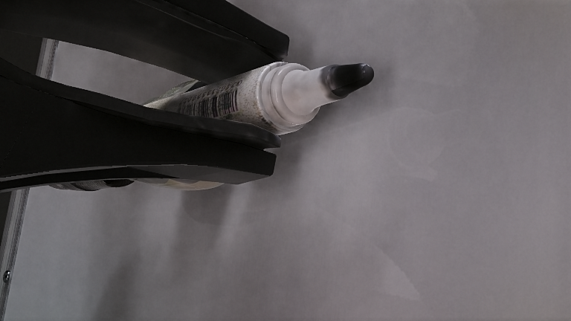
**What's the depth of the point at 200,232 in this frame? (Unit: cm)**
Measured from the camera, the point at 200,232 is 24.6 cm away.

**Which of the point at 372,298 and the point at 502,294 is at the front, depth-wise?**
Of the point at 372,298 and the point at 502,294, the lower depth value goes to the point at 502,294.

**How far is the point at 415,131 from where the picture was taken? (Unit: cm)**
The camera sees the point at 415,131 at a depth of 18.1 cm.

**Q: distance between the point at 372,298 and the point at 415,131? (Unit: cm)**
From the point at 372,298 to the point at 415,131 it is 3.3 cm.

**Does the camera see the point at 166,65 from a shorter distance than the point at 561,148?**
no

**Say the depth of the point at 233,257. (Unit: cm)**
The point at 233,257 sits 22.8 cm from the camera.

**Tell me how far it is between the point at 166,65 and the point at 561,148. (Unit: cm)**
The point at 166,65 and the point at 561,148 are 9.8 cm apart.

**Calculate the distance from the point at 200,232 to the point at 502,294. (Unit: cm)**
Measured point to point, the point at 200,232 and the point at 502,294 are 11.0 cm apart.

